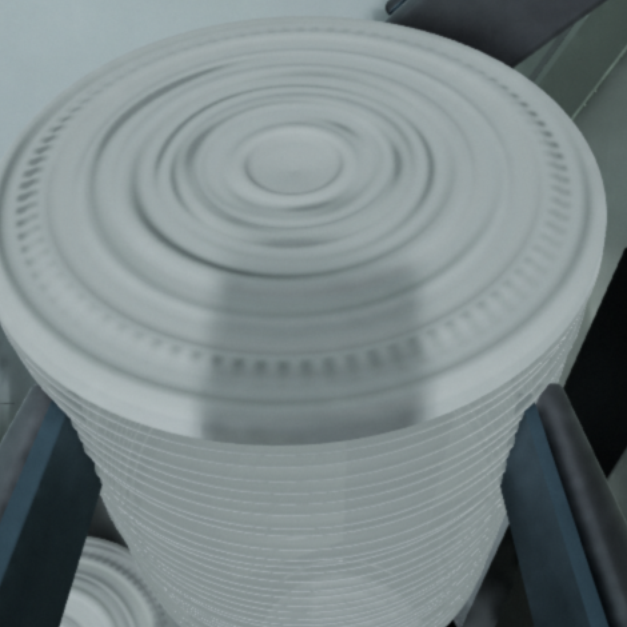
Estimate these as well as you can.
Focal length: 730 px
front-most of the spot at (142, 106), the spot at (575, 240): The spot at (575, 240)
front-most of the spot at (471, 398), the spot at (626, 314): The spot at (471, 398)
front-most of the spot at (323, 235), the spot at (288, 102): The spot at (323, 235)
